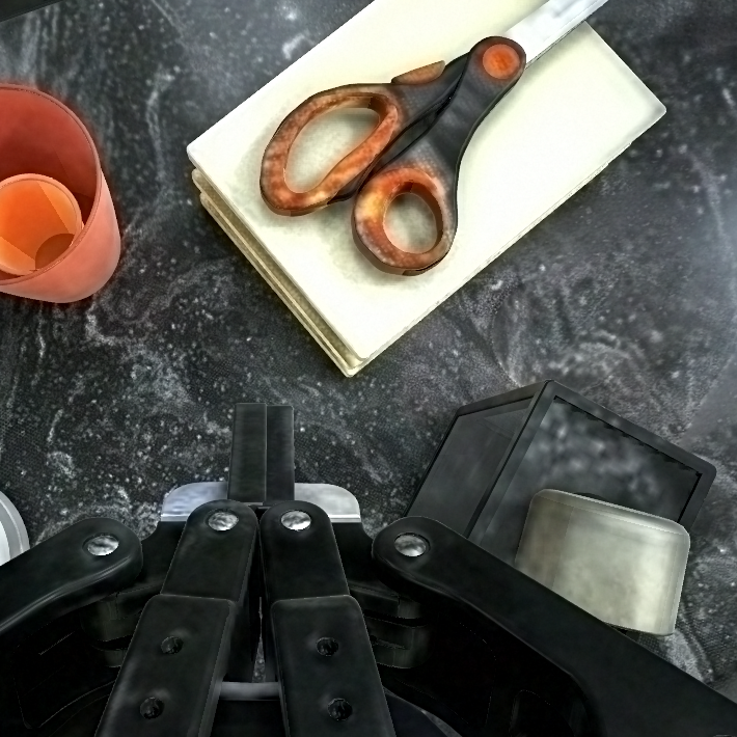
<question>sideways + vertical offset from gripper axis to pixel [261, 174]
Answer in a sentence.</question>
<answer>Relative to where the gripper currently aims, pixel [261, 174] lies 4 millimetres to the left and 31 millimetres up.</answer>
<question>Tell me whether the jaws would still fall short of pixel [261, 174] once pushed 200 millimetres along their axis. Write 1 for yes and 0 for no.</question>
<answer>0</answer>
